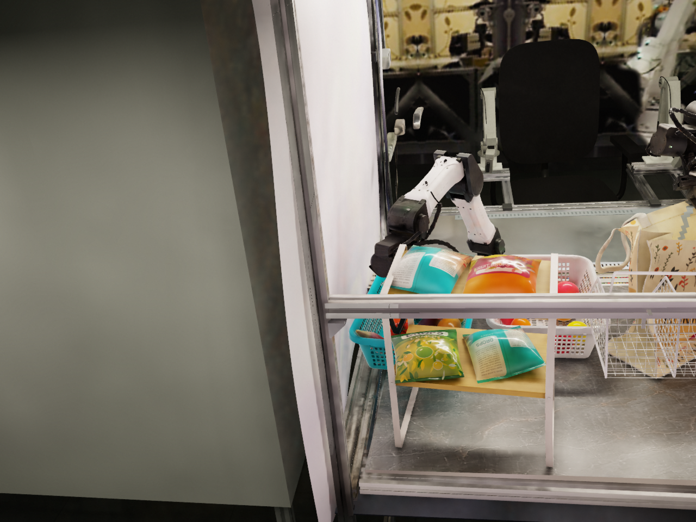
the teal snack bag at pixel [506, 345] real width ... 0.12 m
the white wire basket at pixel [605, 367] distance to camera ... 1.09 m
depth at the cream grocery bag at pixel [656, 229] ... 1.67 m
